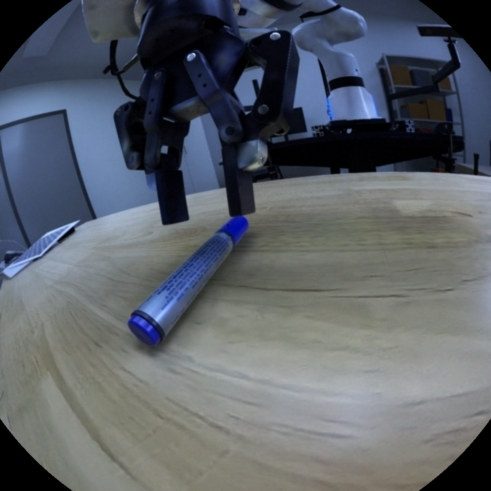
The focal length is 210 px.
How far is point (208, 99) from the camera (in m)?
0.085
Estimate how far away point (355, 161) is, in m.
0.475
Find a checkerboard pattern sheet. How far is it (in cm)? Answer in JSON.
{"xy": [32, 252], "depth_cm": 43.5}
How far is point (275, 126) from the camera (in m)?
0.092
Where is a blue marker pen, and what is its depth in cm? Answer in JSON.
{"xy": [161, 311], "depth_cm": 8.3}
